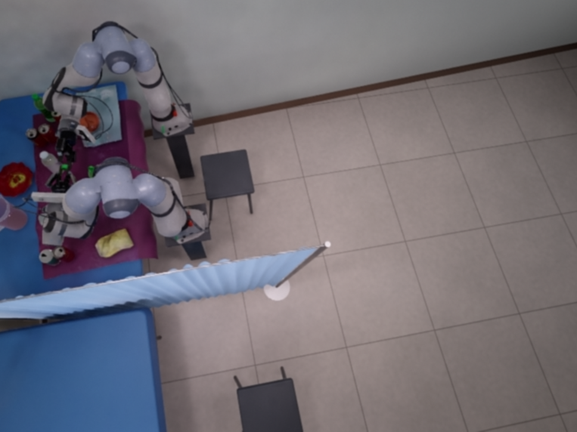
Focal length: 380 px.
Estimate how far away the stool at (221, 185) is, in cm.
232.8
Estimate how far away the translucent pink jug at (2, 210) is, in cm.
179.6
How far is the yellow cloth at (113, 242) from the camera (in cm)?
177.0
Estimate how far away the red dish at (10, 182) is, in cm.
186.9
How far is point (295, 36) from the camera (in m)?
2.263
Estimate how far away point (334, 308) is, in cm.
251.1
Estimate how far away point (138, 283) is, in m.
1.337
